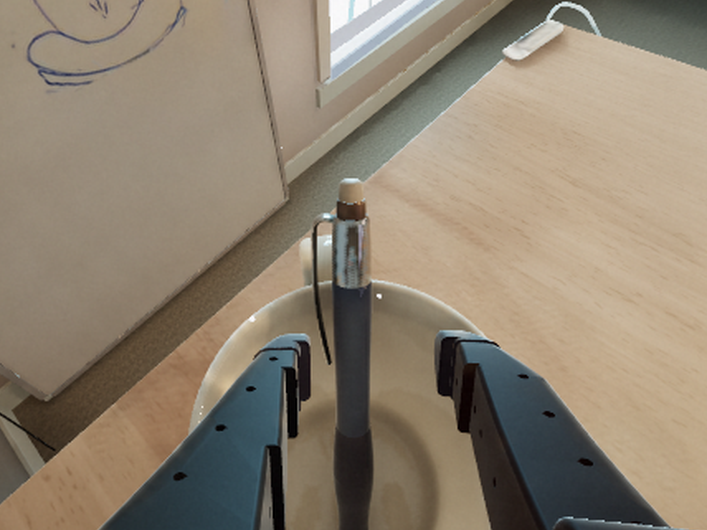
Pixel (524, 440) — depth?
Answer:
6.7 centimeters.
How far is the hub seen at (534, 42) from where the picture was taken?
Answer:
36.2 centimeters.
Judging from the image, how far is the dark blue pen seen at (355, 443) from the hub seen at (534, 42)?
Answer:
35.2 centimeters.
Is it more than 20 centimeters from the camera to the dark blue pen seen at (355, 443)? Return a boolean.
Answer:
False
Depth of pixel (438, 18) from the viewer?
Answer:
166.1 centimeters.
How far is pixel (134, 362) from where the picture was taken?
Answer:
113.5 centimeters.
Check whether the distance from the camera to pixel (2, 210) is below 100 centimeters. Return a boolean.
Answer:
True
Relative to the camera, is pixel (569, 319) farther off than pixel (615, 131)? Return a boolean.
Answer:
False
